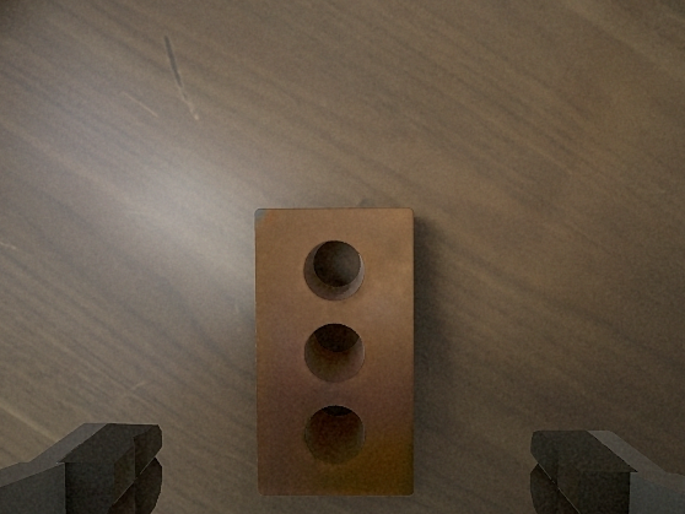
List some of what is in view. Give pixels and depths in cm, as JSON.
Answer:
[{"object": "brown toy brick", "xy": [313, 444], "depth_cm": 14.7}]

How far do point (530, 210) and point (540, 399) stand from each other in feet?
0.272

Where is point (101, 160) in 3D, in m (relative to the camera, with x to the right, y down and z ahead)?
(-0.105, -0.042, 0.175)

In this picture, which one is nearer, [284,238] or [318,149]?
[284,238]

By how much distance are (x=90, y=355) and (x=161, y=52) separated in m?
0.136

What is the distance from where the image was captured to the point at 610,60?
0.170m

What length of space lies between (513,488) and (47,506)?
0.179 m

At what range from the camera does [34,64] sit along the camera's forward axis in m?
0.173

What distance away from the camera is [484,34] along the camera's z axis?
170 mm

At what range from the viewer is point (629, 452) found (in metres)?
0.074

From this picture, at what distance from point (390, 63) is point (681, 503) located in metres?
0.166

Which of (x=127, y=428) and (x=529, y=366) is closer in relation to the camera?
(x=127, y=428)

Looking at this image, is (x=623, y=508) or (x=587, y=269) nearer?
(x=623, y=508)

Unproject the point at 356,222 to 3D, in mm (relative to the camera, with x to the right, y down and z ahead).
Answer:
(5, -12, 137)

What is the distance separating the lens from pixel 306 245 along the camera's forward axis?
5.41 inches

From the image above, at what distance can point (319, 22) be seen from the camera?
171 mm

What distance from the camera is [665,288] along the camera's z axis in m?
0.175

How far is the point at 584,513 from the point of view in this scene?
0.068 meters
